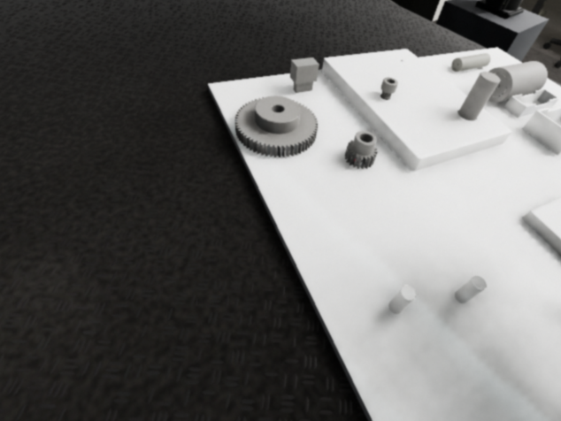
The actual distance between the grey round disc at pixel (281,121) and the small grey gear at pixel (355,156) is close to 57 millimetres.
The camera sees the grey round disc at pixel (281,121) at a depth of 215 millimetres.
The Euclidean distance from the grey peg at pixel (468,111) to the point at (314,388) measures 235 millimetres.
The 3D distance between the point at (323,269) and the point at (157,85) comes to 221 millimetres.
